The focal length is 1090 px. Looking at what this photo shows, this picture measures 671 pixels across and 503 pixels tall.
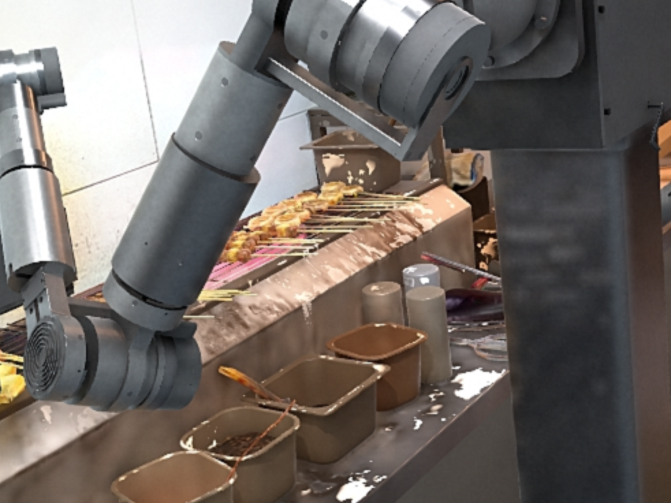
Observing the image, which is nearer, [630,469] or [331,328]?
[630,469]

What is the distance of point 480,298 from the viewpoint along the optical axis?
1948mm

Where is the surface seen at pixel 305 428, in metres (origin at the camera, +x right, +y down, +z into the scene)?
(-0.041, 0.238, 1.470)

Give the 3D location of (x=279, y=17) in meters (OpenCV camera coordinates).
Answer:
(-0.042, -0.177, 0.824)

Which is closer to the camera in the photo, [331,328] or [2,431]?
[2,431]

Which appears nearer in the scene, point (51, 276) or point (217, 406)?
point (51, 276)

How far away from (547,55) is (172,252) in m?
0.381

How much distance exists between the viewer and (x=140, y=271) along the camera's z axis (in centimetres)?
89.4

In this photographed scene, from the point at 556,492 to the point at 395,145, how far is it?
0.600m

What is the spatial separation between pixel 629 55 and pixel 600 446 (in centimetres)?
42.3

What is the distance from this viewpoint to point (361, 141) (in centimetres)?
215.8

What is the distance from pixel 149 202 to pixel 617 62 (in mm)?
463

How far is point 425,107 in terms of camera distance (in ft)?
2.593

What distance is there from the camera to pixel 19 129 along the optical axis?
102.3 cm

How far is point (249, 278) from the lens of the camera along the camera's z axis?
5.369 ft

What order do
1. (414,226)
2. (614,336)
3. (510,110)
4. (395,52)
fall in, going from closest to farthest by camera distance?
1. (395,52)
2. (510,110)
3. (614,336)
4. (414,226)

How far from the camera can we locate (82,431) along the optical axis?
4.249 feet

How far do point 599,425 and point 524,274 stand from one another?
0.600 feet

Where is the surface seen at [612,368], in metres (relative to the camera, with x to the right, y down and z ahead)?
(0.291, 0.123, 1.161)

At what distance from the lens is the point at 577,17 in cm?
96.4

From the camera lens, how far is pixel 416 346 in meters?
1.627

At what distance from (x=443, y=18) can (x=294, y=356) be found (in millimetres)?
935

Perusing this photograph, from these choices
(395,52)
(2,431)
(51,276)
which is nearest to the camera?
(395,52)
